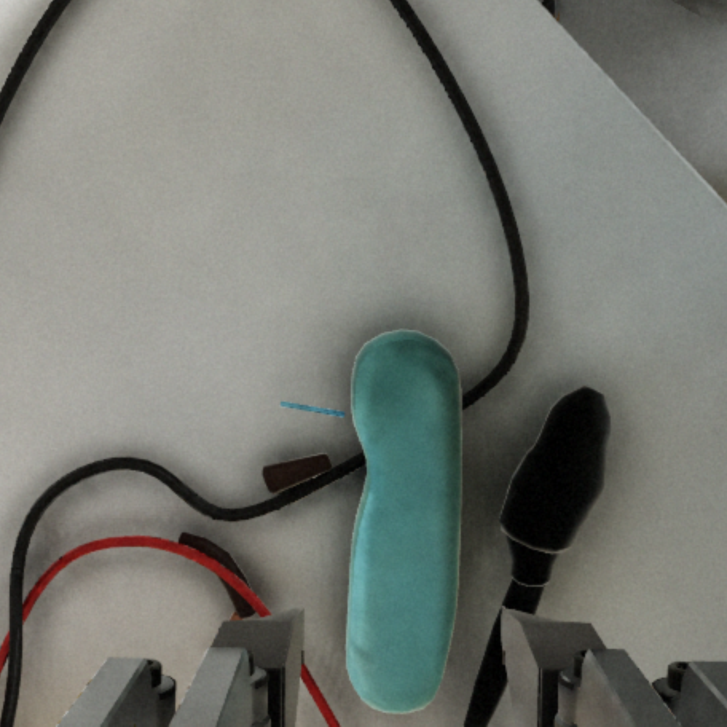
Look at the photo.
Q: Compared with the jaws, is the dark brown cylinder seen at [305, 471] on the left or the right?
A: left
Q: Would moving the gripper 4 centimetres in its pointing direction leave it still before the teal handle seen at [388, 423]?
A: no
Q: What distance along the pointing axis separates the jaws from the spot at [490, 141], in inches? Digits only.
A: 1.7
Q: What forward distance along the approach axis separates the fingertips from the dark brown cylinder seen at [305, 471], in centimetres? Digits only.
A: 4.9
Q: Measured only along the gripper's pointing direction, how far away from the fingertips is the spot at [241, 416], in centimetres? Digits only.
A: 5.3
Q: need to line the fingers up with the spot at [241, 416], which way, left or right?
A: left
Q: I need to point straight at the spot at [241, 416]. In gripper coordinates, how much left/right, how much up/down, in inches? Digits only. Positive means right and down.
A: (-1.5, -1.4)
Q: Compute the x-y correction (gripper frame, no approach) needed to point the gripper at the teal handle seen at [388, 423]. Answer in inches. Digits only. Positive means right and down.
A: (-0.1, -1.4)
